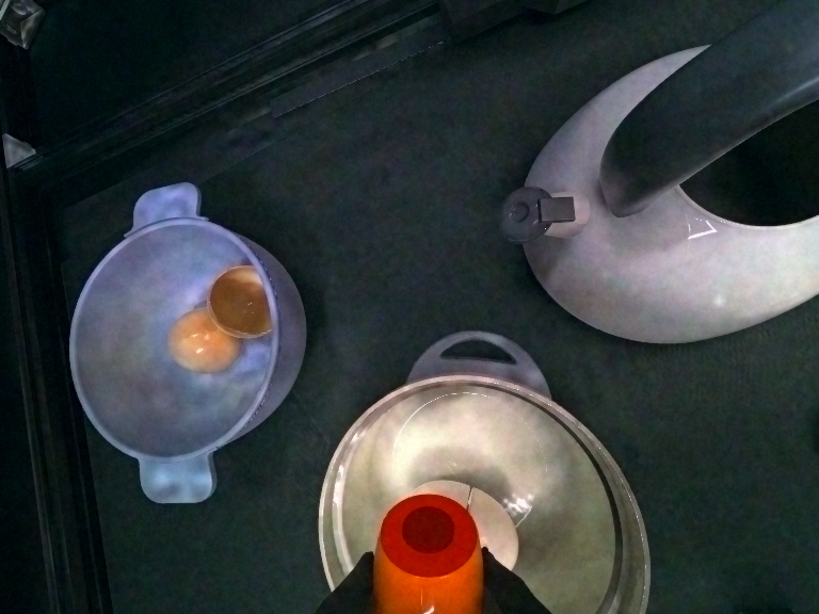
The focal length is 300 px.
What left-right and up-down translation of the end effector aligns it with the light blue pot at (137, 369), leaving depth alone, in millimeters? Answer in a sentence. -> Move the gripper 169mm left and 25mm up.
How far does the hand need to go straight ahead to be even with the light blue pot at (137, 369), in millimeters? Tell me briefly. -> Close to 94mm.
